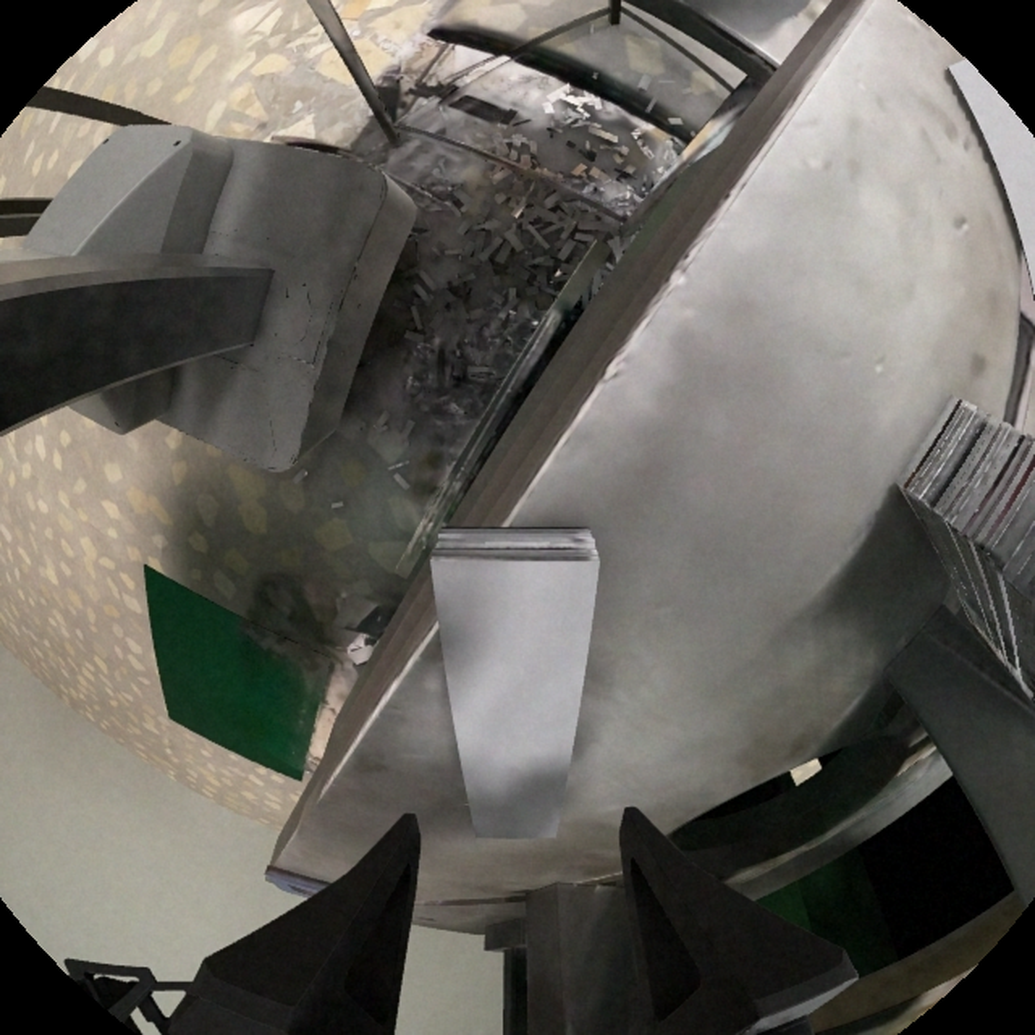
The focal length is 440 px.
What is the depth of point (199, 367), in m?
0.560
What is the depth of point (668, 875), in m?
0.066
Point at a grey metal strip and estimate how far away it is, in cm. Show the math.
Position in the image: (518, 537)
Endpoints: (438, 535), (591, 535)
Size in the image = 591 − 438 = 153 px
Actual size ≈ 3.6 cm
Distance = focal length × actual size ÷ size in the image = 440 × 3.6 ÷ 153 = 10.4 cm
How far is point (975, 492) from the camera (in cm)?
7.3
